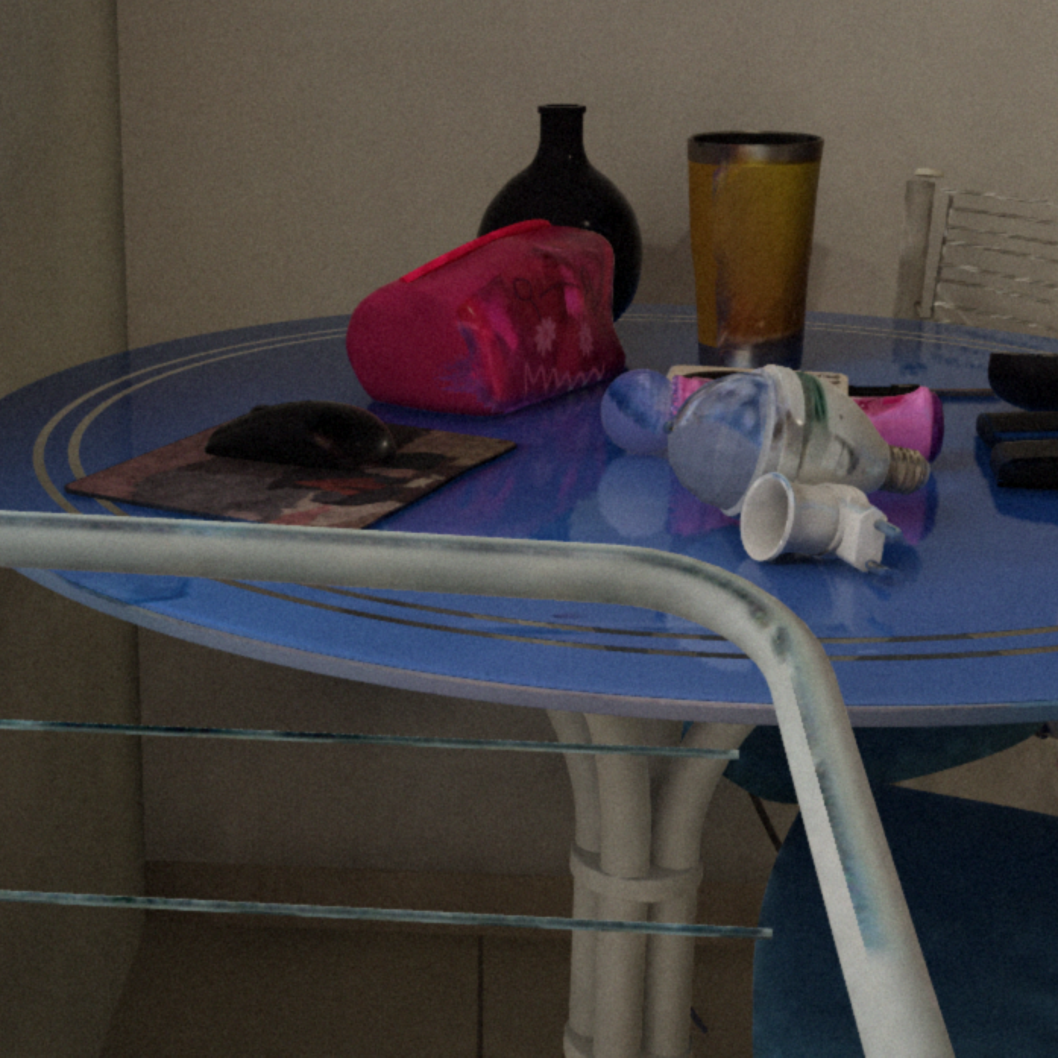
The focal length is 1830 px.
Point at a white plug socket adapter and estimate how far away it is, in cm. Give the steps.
Location: (826, 512)
Edge pixels: (817, 557), (827, 483)
Size in the image = √((827 − 817)² + (557 − 483)²) = 75 px
True size ≈ 3.6 cm
Depth = focal length × true size / size in the image = 1830 × 3.6 / 75 = 87.8 cm
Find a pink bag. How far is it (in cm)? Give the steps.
Location: (512, 322)
Edge pixels: (460, 246), (517, 409)
Size in the image = √((517 − 460)² + (409 − 246)²) = 173 px
True size ≈ 11.5 cm
Depth = focal length × true size / size in the image = 1830 × 11.5 / 173 = 121.6 cm
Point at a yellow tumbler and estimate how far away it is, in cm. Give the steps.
Location: (739, 228)
Edge pixels: (690, 247), (811, 251)
Size in the image = √((811 − 690)² + (251 − 247)²) = 121 px
True size ≈ 8.2 cm
Depth = focal length × true size / size in the image = 1830 × 8.2 / 121 = 124.0 cm
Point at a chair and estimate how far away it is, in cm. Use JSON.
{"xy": [917, 199], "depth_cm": 168.6}
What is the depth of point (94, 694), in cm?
179.0
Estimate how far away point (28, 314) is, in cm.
149.8
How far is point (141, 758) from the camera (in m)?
2.052
